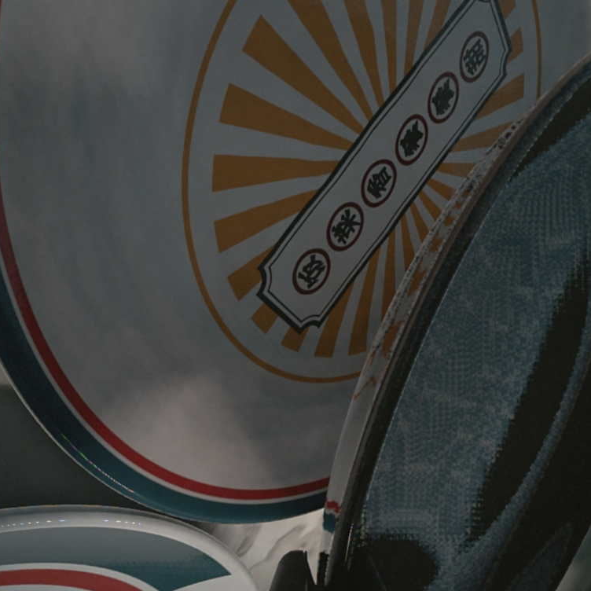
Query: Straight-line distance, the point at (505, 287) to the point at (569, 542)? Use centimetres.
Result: 9.9
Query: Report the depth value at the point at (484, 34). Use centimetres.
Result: 14.3
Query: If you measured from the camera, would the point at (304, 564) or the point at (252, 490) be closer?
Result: point at (304, 564)
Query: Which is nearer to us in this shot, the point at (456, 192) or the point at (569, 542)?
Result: point at (456, 192)
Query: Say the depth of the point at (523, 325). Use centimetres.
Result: 13.8
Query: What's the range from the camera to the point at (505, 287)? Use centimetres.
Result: 12.5
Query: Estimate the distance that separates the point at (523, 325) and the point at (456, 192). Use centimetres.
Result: 6.3
